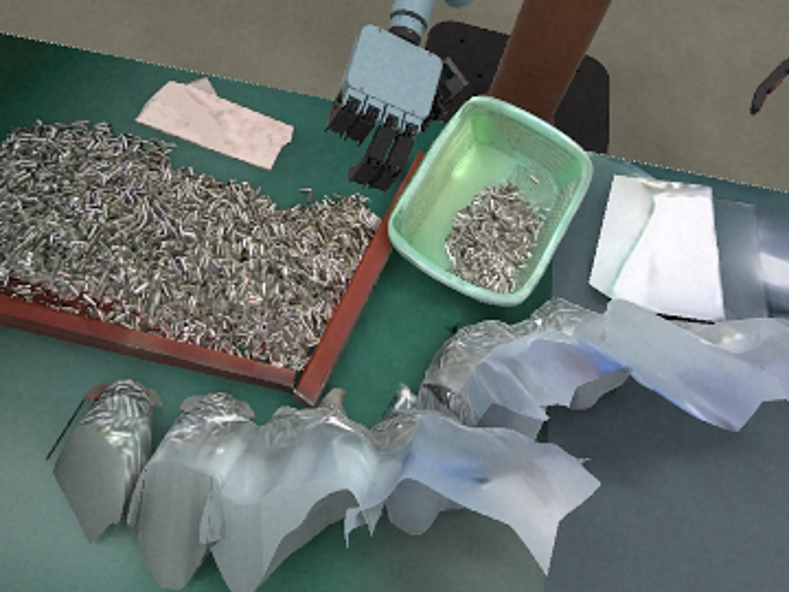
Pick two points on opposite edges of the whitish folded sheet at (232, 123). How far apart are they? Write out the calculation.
Physical size ~ 19.7 cm
Edge pixels: (156, 94), (286, 144)
Size in the image = sqrt((286 - 156)**2 + (144 - 94)**2) = 139 px
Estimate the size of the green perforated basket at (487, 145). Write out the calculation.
Physical size ~ 22.3 cm
Edge pixels: (421, 161), (560, 239)
Size in the image = sqrt((560 - 421)**2 + (239 - 161)**2) = 159 px
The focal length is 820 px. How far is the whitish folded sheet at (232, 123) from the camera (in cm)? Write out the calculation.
Distance from the camera = focal length * physical size / size in the image = 820 * 19.7 / 139 = 116.2 cm
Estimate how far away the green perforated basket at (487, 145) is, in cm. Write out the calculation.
Distance from the camera = focal length * physical size / size in the image = 820 * 22.3 / 159 = 115.0 cm
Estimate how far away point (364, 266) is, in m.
1.09
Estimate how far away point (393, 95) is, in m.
0.97
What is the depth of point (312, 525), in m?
0.91
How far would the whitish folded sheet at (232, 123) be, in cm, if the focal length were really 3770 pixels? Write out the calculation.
Distance from the camera = focal length * physical size / size in the image = 3770 * 19.7 / 139 = 534.3 cm
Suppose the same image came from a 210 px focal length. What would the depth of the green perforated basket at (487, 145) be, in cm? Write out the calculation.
Distance from the camera = focal length * physical size / size in the image = 210 * 22.3 / 159 = 29.5 cm
